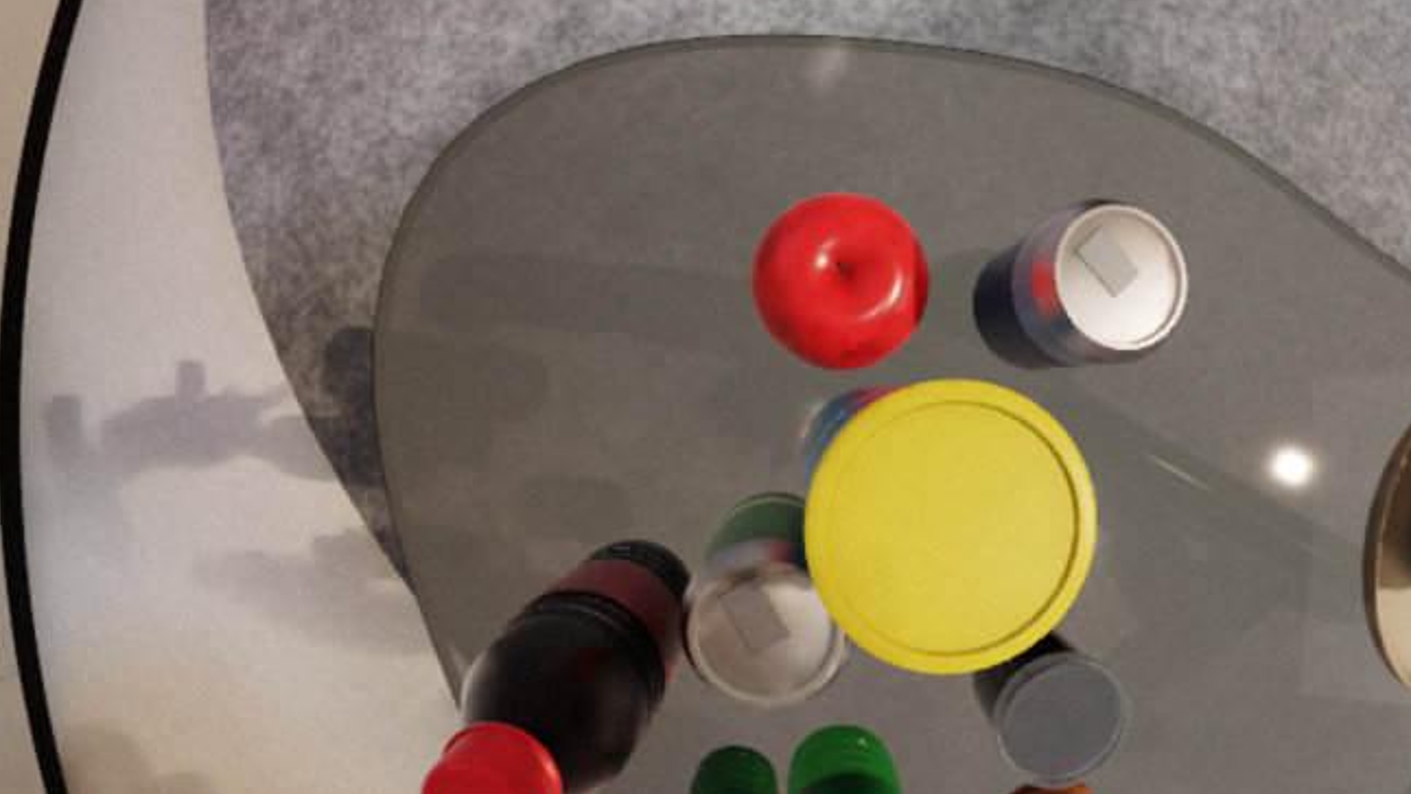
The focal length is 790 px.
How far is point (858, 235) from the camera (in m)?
0.298
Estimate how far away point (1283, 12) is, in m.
0.734
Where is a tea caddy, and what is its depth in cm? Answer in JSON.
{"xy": [981, 508], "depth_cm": 17.6}
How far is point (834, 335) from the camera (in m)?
0.303
